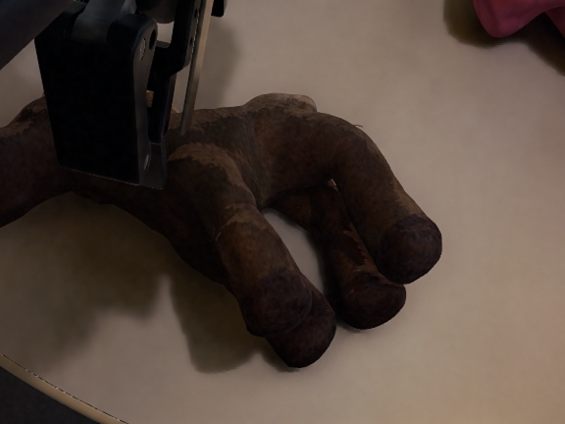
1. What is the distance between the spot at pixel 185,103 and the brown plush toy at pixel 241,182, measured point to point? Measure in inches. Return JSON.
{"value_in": 3.2}
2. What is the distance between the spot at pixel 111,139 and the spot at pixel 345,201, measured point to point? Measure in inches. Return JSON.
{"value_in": 6.0}
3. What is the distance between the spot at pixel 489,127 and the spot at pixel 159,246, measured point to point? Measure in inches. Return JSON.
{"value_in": 7.7}
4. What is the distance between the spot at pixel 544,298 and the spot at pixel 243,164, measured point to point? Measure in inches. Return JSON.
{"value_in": 6.5}
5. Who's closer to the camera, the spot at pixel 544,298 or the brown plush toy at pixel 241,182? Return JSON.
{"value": "brown plush toy at pixel 241,182"}
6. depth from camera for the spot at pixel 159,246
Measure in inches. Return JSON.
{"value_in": 14.8}
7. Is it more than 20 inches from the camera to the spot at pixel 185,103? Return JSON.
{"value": false}
